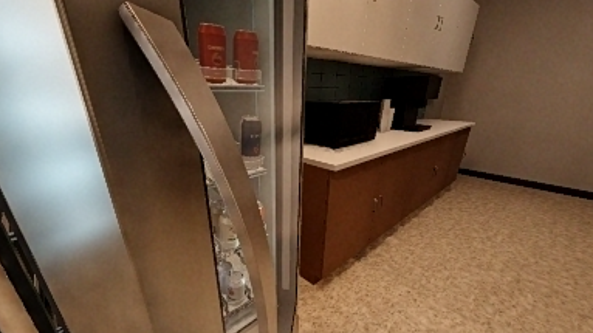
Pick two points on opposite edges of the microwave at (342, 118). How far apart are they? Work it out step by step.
True size ≈ 29.0 cm
Edges: (342, 101), (342, 147)
Apparent size = 147 − 101 = 46 px
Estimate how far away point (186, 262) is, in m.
0.127
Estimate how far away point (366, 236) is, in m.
1.938
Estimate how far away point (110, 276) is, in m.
0.097
